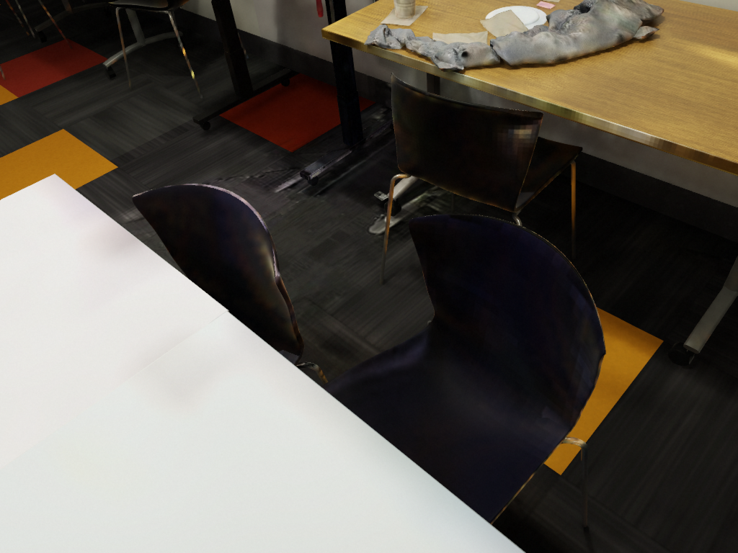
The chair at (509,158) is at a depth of 1.57 m.
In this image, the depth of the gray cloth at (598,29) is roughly 1.65 m.
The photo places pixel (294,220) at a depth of 2.51 m.
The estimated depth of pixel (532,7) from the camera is 1.91 m.
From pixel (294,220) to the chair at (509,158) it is 1.17 m.
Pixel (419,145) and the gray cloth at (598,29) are 0.58 m apart.
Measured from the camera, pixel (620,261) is 2.18 m away.
